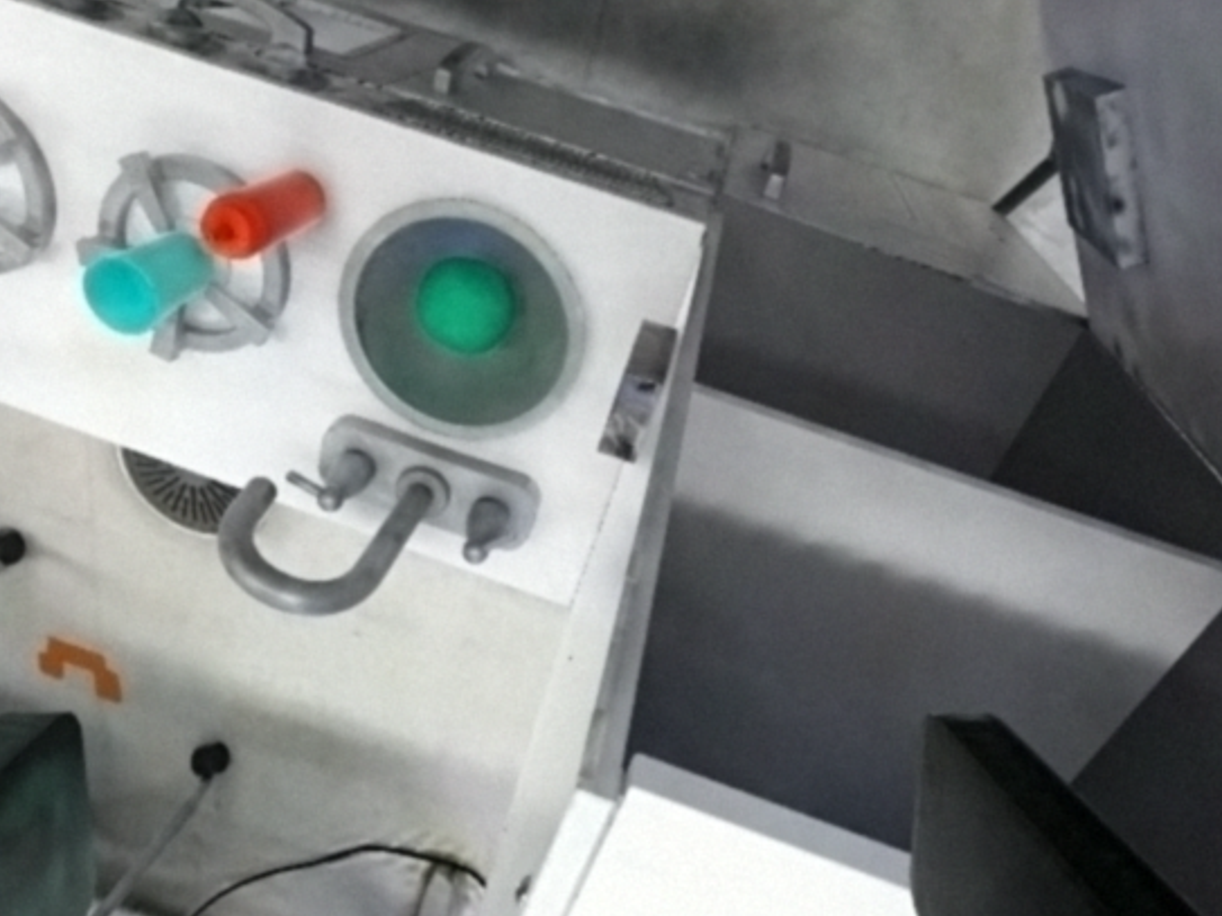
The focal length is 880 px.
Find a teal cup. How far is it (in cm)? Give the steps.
Location: (156, 271)
Opposite edges: (96, 315), (195, 238)
Size in pixels = sqrt((195 - 96)^2 + (315 - 238)^2) = 125 px
Physical size: about 7.6 cm
Depth = focal length * physical size / size in pixels = 880 * 7.6 / 125 = 53.5 cm
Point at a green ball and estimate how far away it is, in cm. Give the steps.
Location: (480, 309)
Opposite edges: (420, 282), (510, 327)
Size in pixels = sqrt((510 - 420)^2 + (327 - 282)^2) = 101 px
Physical size: about 6.6 cm
Depth = focal length * physical size / size in pixels = 880 * 6.6 / 101 = 57.5 cm
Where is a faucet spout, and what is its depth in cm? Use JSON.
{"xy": [232, 545], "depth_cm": 48.5}
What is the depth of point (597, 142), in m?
0.615
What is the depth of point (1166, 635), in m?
0.374
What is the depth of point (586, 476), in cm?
59.4
